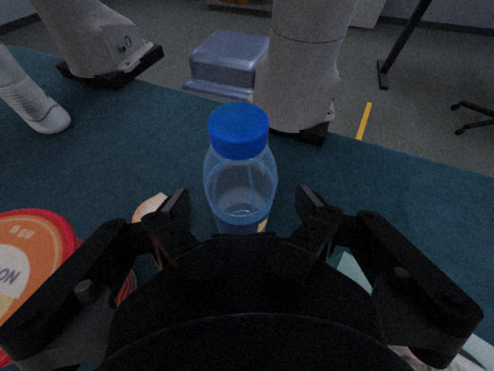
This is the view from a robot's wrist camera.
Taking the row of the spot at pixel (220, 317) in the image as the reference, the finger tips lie above it.
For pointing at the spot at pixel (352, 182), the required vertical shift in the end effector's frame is down.
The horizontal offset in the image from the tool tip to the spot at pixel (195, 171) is 8.2 centimetres to the left.
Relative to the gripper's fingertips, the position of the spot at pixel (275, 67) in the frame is higher.
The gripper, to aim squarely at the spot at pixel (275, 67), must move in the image up.
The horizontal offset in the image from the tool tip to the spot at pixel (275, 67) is 5.6 centimetres to the right.
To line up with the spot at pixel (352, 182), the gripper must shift right.
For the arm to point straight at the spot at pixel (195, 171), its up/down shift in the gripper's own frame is 3.6 centimetres down.
